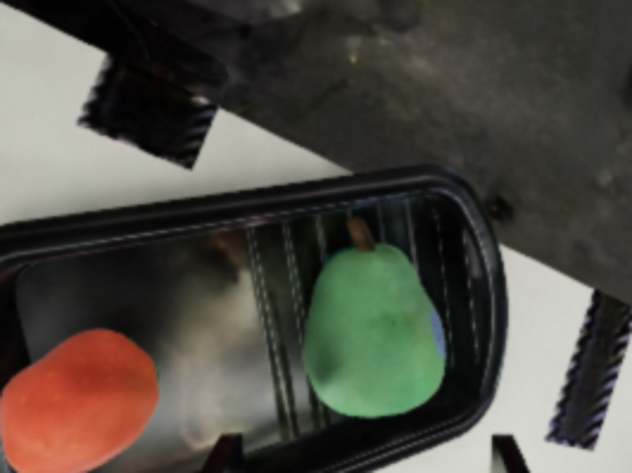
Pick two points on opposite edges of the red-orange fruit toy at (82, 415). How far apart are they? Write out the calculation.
True size ≈ 4.4 cm
Endpoints: (42, 358), (111, 455)
Size in the image = √((111 − 42)² + (455 − 358)²) = 119 px
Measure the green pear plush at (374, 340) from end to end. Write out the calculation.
True size ≈ 8.1 cm
Endpoints: (374, 242), (374, 415)
Size in the image = 415 − 242 = 173 px
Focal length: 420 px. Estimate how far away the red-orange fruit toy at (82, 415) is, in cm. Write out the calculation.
Distance from the camera = focal length × true size ÷ size in the image = 420 × 4.4 ÷ 119 = 15.5 cm
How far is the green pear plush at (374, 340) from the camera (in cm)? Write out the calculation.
Distance from the camera = focal length × true size ÷ size in the image = 420 × 8.1 ÷ 173 = 19.7 cm
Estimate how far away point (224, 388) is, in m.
0.215
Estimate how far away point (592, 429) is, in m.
0.314
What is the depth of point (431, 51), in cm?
107.9
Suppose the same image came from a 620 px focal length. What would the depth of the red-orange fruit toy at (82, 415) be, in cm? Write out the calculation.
Distance from the camera = focal length × true size ÷ size in the image = 620 × 4.4 ÷ 119 = 22.9 cm
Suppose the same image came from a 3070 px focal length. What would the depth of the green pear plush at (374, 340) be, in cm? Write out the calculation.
Distance from the camera = focal length × true size ÷ size in the image = 3070 × 8.1 ÷ 173 = 143.7 cm
